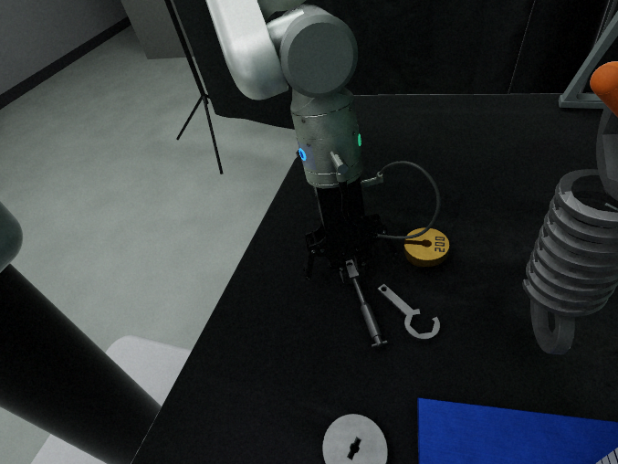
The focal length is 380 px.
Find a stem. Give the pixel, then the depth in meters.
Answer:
(370, 316), 0.414 meters

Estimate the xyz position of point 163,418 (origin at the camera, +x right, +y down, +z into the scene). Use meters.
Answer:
(-0.149, 0.191, 0.388)

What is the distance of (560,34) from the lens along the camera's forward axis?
0.849 m

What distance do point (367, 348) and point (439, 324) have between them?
0.260 feet

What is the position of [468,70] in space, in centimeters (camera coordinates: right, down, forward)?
(49.8, -50.4, 120.2)

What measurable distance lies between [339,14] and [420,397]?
50.88 inches

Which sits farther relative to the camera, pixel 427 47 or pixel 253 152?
pixel 253 152

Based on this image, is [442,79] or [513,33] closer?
[513,33]

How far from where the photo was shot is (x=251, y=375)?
1.329 feet

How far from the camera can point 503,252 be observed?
462mm

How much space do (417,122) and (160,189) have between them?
1.627 meters

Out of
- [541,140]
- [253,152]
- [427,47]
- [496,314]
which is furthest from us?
[253,152]

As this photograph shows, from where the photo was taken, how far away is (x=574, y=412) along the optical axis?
33.8cm

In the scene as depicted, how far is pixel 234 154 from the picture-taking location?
2.090m

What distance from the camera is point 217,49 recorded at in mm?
1690

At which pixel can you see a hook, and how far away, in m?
(403, 309), 0.425 m

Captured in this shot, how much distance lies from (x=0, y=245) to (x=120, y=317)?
1163mm

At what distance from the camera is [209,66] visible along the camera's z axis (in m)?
1.783

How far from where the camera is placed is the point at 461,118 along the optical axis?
2.183 ft
